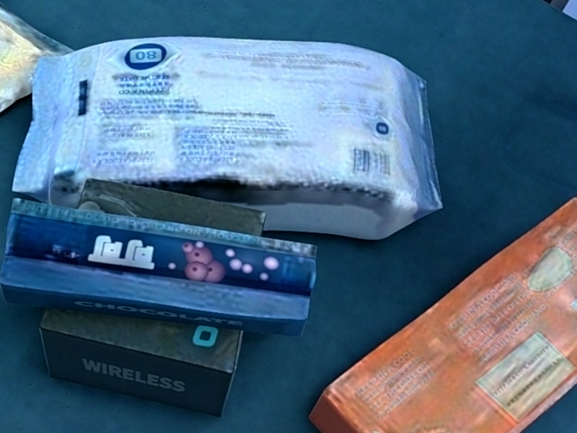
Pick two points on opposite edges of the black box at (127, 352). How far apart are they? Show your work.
True size ≈ 10.6 cm
Edges: (41, 336), (234, 374)
Size in the image = sqrt((234 - 41)^2 + (374 - 336)^2) = 197 px
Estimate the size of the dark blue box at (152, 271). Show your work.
True size ≈ 16.1 cm
Edges: (6, 249), (310, 296)
Size in the image = sqrt((310 - 6)^2 + (296 - 249)^2) = 308 px
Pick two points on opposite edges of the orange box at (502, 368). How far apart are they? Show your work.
True size ≈ 8.6 cm
Edges: (442, 298), (542, 414)
Size in the image = sqrt((542 - 442)^2 + (414 - 298)^2) = 153 px
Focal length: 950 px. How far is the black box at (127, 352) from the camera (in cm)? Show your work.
Depth = focal length * true size / size in the image = 950 * 10.6 / 197 = 51.1 cm
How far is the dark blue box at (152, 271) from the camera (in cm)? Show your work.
Depth = focal length * true size / size in the image = 950 * 16.1 / 308 = 49.7 cm
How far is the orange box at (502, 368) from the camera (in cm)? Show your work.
Depth = focal length * true size / size in the image = 950 * 8.6 / 153 = 53.4 cm
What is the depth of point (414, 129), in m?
0.613
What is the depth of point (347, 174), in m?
0.567
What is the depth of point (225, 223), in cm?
54.1
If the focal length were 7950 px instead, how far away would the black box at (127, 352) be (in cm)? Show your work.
Depth = focal length * true size / size in the image = 7950 * 10.6 / 197 = 427.8 cm
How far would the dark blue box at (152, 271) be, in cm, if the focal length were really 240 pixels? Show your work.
Depth = focal length * true size / size in the image = 240 * 16.1 / 308 = 12.5 cm
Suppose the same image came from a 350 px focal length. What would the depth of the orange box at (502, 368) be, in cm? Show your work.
Depth = focal length * true size / size in the image = 350 * 8.6 / 153 = 19.7 cm
